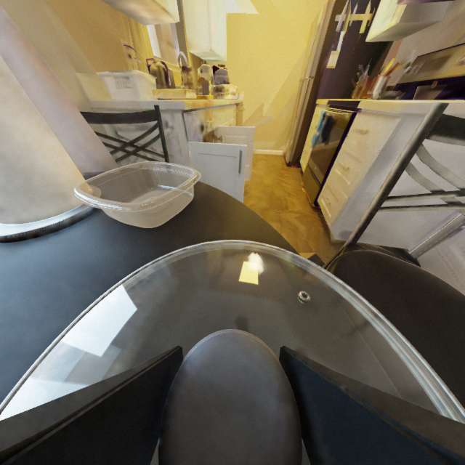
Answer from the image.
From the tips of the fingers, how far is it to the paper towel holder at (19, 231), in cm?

34.2 cm.

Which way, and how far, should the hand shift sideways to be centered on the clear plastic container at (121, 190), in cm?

My estimate is 22.1 cm left.

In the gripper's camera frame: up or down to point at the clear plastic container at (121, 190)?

Move the hand up.

